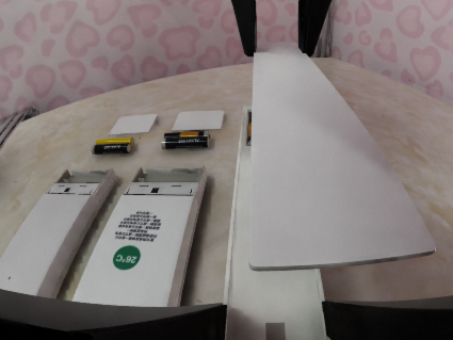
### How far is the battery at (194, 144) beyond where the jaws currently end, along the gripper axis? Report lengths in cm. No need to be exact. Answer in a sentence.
The fingertips would come level with the battery at (194, 144) after a forward move of 15 cm.

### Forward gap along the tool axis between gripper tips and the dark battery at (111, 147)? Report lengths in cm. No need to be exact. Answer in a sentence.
Looking down the gripper's axis, the fingertips are behind the dark battery at (111, 147) by 15 cm.

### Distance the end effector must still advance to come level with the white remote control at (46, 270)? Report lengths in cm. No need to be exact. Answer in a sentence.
The white remote control at (46, 270) lies ahead of the gripper tips, along the gripper axis, by 4 cm.

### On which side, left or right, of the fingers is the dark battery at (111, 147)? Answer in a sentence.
With the gripper as reference, the dark battery at (111, 147) sits to the left.

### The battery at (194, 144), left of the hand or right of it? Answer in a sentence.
To reach the battery at (194, 144), the hand has to go left.

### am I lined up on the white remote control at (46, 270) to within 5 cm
no

